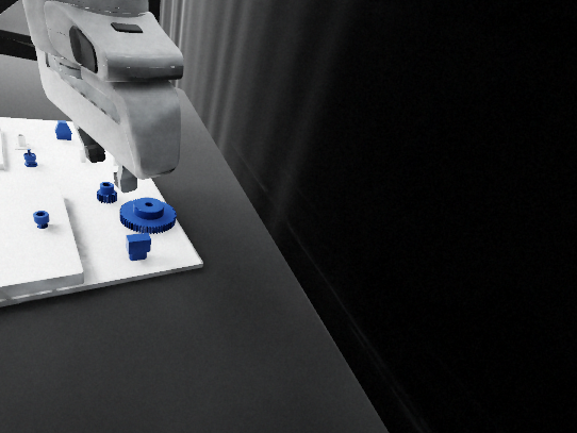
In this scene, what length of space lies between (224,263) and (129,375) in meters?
0.159

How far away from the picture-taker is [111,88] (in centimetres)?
24.0

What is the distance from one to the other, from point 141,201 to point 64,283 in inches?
5.19

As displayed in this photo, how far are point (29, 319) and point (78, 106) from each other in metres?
0.194

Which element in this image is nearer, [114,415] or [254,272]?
[114,415]

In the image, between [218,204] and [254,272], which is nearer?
[254,272]

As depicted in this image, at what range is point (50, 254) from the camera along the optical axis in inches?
11.15

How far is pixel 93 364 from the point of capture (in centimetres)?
23.3

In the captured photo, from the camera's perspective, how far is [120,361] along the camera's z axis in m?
0.241

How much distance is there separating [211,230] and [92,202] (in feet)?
0.466

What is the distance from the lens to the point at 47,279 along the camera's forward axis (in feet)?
0.858

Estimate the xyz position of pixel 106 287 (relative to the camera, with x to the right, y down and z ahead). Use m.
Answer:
(-0.170, 0.067, 0.295)

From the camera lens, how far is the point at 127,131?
251 mm

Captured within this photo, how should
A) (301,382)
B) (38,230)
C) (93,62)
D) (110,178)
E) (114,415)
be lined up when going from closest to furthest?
1. (114,415)
2. (93,62)
3. (301,382)
4. (38,230)
5. (110,178)

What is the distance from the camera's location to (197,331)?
284mm

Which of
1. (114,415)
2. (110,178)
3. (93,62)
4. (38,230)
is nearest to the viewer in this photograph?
(114,415)

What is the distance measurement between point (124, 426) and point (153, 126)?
21.7cm

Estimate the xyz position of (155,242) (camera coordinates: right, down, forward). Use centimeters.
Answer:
(-14.9, 3.0, 35.8)

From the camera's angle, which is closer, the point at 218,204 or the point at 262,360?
the point at 262,360

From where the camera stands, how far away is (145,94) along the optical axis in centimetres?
25.2

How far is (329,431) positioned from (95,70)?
316 mm

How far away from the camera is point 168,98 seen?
265mm

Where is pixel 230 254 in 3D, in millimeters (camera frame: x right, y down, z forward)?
(-71, 48, 388)
